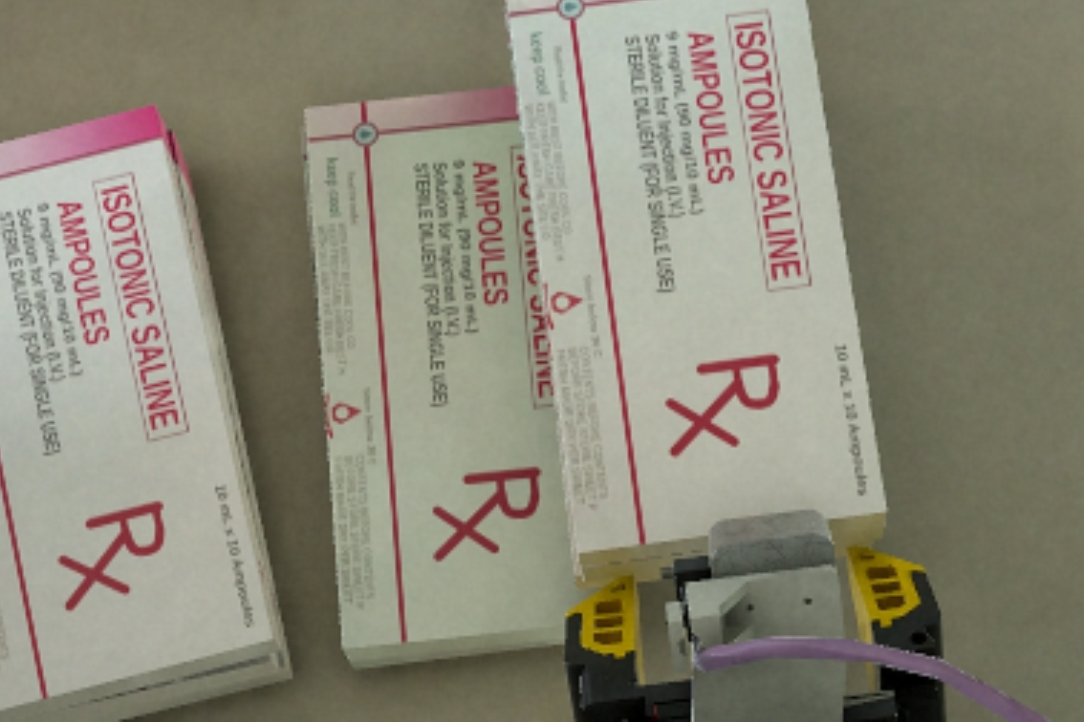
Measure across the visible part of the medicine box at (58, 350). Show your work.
Real size ≈ 22.7 cm
Edge pixels: (12, 140), (134, 690)
Apparent size = √((134 - 12)² + (690 - 140)²) = 563 px
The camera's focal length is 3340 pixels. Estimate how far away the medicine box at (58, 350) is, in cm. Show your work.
Depth = focal length × real size / apparent size = 3340 × 22.7 / 563 = 134.7 cm
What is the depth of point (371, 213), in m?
1.338
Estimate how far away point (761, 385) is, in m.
1.212
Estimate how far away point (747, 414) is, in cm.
120.8
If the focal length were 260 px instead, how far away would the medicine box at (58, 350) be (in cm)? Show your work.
Depth = focal length × real size / apparent size = 260 × 22.7 / 563 = 10.5 cm
